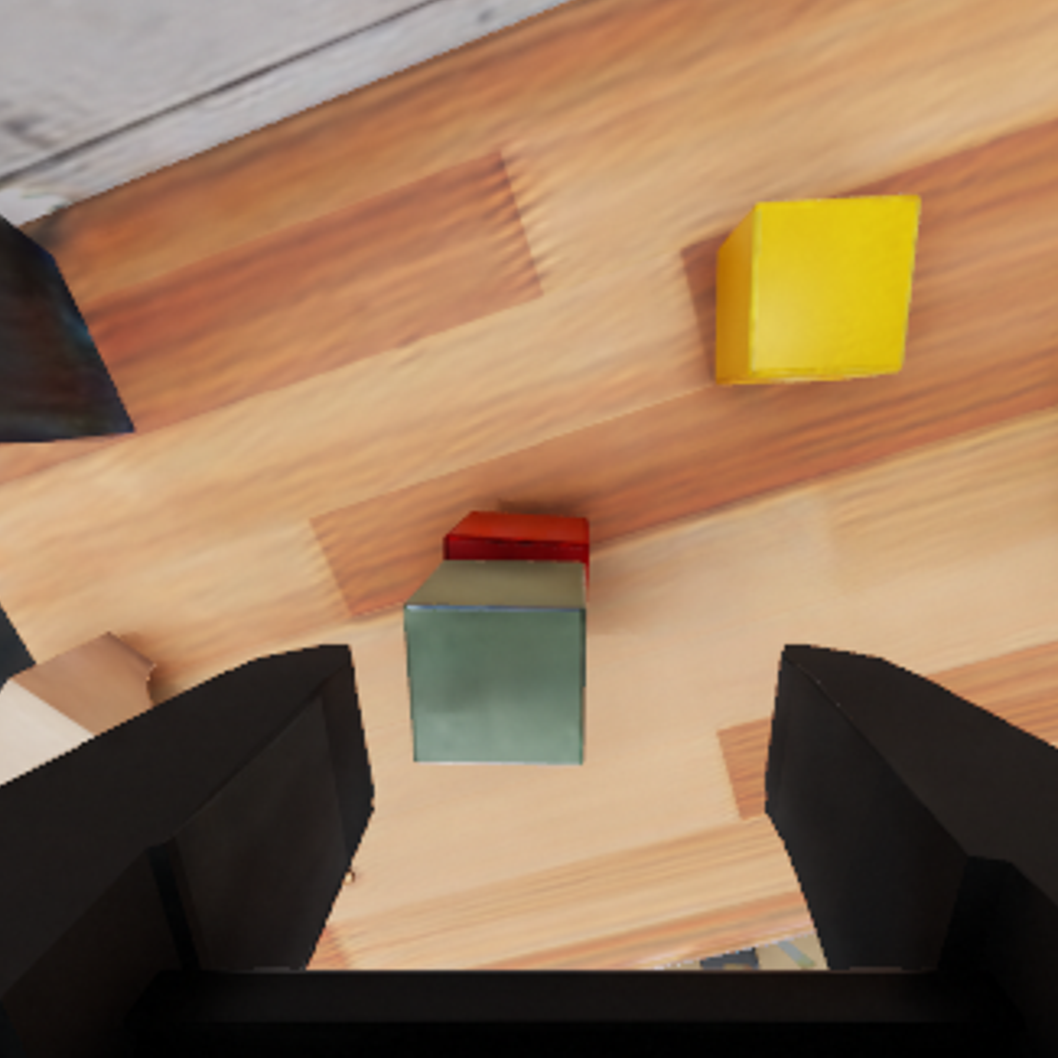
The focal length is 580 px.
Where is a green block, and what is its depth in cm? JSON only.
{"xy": [519, 665], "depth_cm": 9.4}
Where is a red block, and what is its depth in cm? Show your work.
Position in the image: (542, 542)
Edges: (453, 527), (589, 552)
Apparent size = √((589 - 453)² + (552 - 527)²) = 138 px
Physical size ≈ 3.0 cm
Distance = focal length · physical size / apparent size = 580 · 3.0 / 138 = 12.6 cm
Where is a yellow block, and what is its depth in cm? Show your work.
Position in the image: (779, 310)
Edges: (716, 289), (911, 289)
Apparent size = 911 - 716 = 195 px
Physical size ≈ 3.7 cm
Distance = focal length · physical size / apparent size = 580 · 3.7 / 195 = 11.0 cm
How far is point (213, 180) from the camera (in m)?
0.126
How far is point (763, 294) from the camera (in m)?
0.104
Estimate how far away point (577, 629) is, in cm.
9.2
